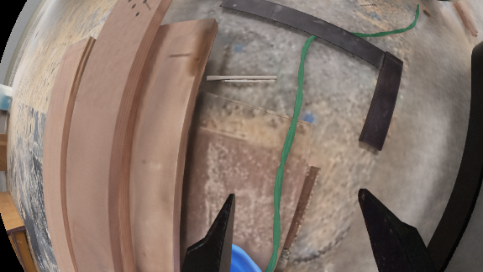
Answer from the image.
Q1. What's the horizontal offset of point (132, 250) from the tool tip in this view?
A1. 18.8 cm to the left

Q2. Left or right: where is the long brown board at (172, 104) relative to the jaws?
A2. Left

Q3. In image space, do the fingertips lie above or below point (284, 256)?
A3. Above

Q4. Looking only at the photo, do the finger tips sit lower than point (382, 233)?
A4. No

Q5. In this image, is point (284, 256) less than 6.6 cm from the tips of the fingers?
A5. No

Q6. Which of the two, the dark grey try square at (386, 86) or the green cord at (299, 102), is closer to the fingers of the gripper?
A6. The green cord

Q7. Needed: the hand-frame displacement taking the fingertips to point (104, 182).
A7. 18.6 cm to the left, 4.8 cm down and 4.0 cm forward

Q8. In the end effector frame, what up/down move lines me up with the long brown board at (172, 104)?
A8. 0.8 cm up

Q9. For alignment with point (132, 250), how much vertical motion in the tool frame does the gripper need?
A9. 14.7 cm down

